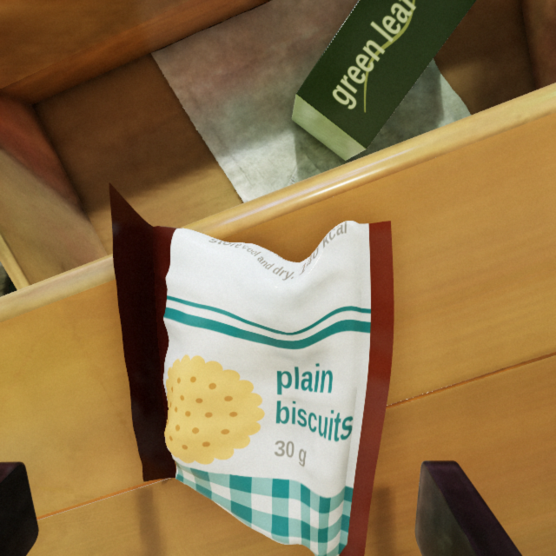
Input: How much extra distance from the camera does the spot at pixel (184, 75) have compared with the spot at pixel (446, 433)? Round it.
Output: Roughly 7 inches
Input: The spot at pixel (184, 75) is how far from the plastic wrapper near (274, 356)? Round it.
Output: Roughly 13 inches
Input: I need to know which is nearer the camera, the spot at pixel (326, 21) or the spot at pixel (208, 378).
Output: The spot at pixel (208, 378)
Input: I need the depth offset of the spot at pixel (273, 39) relative to the spot at pixel (202, 547), please. Round it.
Output: Roughly 7 inches
